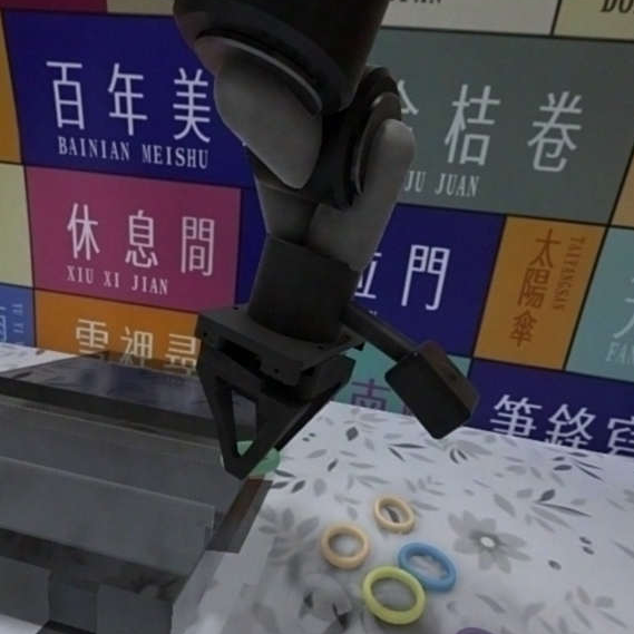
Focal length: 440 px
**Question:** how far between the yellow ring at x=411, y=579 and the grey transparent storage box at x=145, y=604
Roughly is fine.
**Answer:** The distance is about 0.18 m.

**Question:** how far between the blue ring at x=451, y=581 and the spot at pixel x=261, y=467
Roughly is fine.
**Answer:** The distance is about 0.16 m.

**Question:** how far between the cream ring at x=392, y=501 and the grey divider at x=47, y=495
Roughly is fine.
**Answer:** The distance is about 0.27 m.

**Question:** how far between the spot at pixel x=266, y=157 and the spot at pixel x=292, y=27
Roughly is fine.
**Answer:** The distance is about 0.05 m.

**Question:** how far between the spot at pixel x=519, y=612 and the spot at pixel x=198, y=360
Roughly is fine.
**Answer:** The distance is about 0.27 m.

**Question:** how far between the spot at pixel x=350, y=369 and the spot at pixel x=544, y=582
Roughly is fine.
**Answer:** The distance is about 0.22 m.

